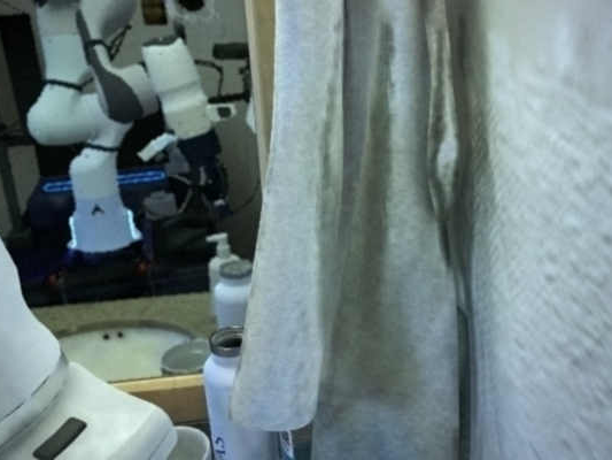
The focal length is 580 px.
Would the spot at pixel <402, 242> be farther from the viewpoint than the spot at pixel <232, 127>?
no
Would the spot at pixel <200, 160> be farther from the viewpoint than the spot at pixel <317, 32>?
yes
What's the spatial distance between the spot at pixel <232, 127> and the spot at pixel <317, 32>?
42.9 cm
I want to know how far the spot at pixel <320, 32> is from the camera.
26.8 cm
